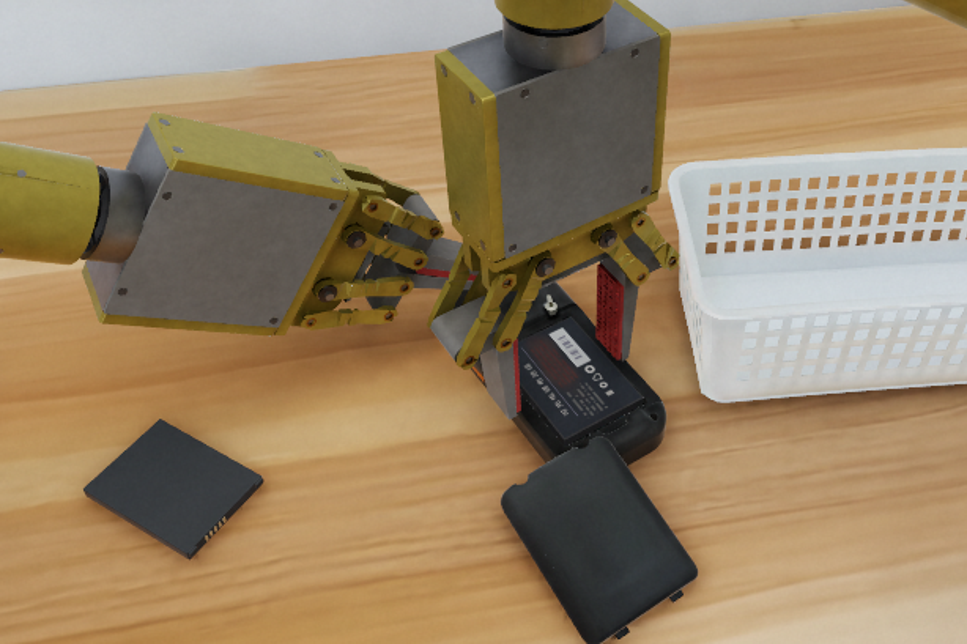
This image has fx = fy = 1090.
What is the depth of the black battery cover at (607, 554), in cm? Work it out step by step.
True size ≈ 8.6 cm
Opposite edges: (546, 463), (646, 612)
Apparent size = sqrt((646 - 546)^2 + (612 - 463)^2) = 179 px
Distance = focal length * true size / apparent size = 1090 * 8.6 / 179 = 52.4 cm
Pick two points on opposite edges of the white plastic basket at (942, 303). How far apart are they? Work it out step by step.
True size ≈ 14.0 cm
Opposite edges: (888, 151), (906, 386)
Apparent size = sqrt((906 - 888)^2 + (386 - 151)^2) = 236 px
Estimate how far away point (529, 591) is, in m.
0.527
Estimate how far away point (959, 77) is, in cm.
87.9
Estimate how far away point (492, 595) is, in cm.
52.4
